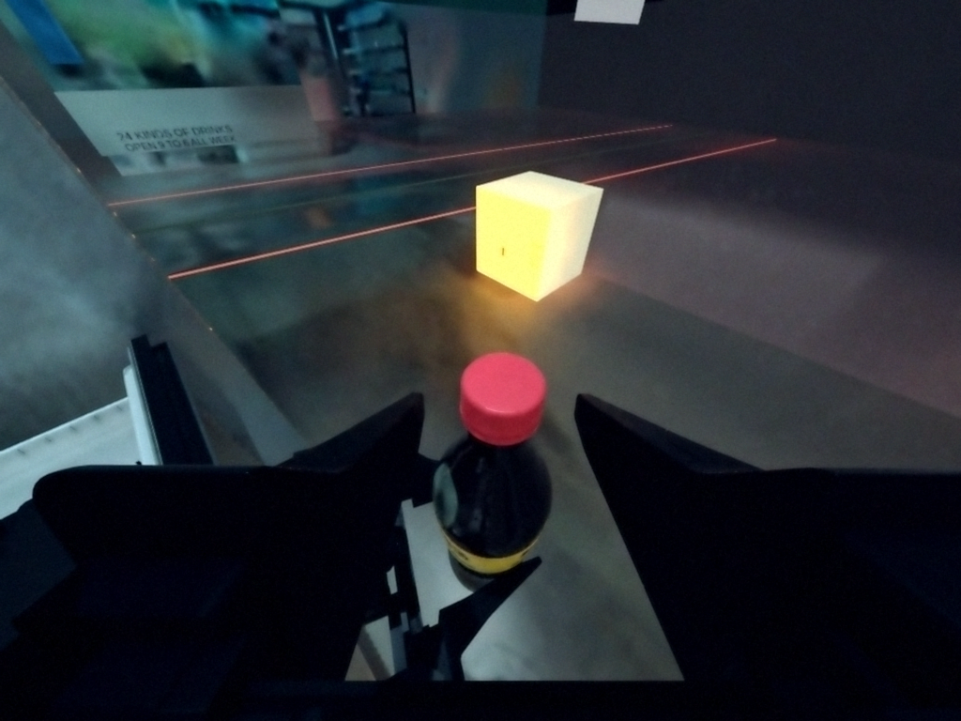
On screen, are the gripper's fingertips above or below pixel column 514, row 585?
In the image, the gripper's fingertips are above pixel column 514, row 585.
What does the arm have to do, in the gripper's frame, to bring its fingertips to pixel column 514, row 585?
The fingertips need to go 1.3 cm to the right, 13.0 cm down and 1.5 cm forward.
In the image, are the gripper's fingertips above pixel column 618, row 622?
Yes.
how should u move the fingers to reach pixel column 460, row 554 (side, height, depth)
I'd say 1.8 cm to the left, 9.6 cm down and 1.0 cm forward.
